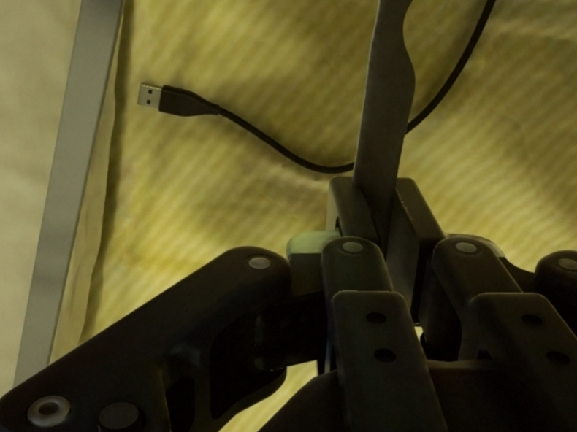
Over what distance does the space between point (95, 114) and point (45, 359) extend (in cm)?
7.8

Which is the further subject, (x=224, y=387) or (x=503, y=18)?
(x=503, y=18)

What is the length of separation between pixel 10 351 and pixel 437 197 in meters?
0.244

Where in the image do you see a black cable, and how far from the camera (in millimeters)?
[161, 100], 360 millimeters

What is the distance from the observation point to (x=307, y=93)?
361mm

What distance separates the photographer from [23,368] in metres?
0.192

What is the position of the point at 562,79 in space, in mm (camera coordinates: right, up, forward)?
(144, 72, 352)

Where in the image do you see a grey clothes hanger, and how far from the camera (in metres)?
(90, 47), 0.146 metres

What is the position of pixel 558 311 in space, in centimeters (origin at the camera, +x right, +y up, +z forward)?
(5.0, -1.8, 12.3)

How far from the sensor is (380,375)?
0.289ft

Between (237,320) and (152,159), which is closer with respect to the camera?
(237,320)

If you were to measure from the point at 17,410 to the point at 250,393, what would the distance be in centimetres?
4.8

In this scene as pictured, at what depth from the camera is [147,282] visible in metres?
0.424

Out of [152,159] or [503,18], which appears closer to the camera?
[503,18]

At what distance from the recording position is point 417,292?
142 mm

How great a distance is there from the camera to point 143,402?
0.088 meters

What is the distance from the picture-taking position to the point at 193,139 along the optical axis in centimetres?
38.1

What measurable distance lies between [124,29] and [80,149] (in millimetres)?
216

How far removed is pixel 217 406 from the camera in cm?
12.0
